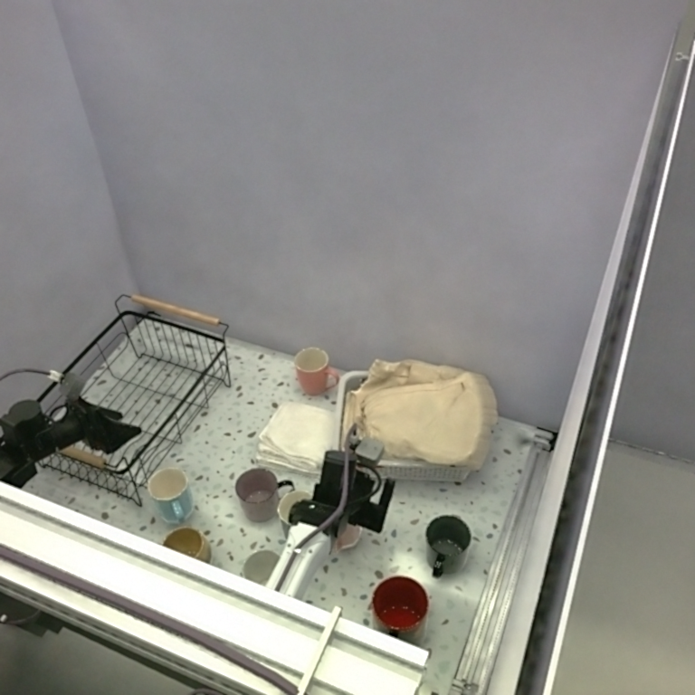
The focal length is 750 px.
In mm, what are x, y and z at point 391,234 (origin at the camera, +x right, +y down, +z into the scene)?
(93, -237, 1591)

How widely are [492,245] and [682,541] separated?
72.7 cm

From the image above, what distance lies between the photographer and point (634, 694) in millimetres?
1347

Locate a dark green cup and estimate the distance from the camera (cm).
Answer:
[450,531], 155.4 cm

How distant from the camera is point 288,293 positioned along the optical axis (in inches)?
72.72

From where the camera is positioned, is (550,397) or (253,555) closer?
(253,555)

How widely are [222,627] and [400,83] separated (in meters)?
1.11

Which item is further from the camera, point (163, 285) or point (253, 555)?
point (163, 285)

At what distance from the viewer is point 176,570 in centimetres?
49.5

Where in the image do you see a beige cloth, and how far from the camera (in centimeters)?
[435,403], 167.2 centimeters

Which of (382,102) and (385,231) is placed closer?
(382,102)

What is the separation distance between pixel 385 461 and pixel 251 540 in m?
0.33

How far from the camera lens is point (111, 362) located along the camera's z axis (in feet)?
6.23

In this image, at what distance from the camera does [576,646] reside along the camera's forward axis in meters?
1.41

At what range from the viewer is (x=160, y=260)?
1.96 meters

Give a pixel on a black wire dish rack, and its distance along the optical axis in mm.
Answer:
(89,459), 1514 mm

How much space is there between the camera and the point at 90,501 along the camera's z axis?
1682 millimetres

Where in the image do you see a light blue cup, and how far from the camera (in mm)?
(166,488), 1637 mm

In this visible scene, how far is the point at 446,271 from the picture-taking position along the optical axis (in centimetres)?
159.6

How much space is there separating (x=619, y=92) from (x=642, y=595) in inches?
37.17

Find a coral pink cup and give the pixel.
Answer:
[313, 358]

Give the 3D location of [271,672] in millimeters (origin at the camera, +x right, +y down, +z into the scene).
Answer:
(-43, 184, 426)
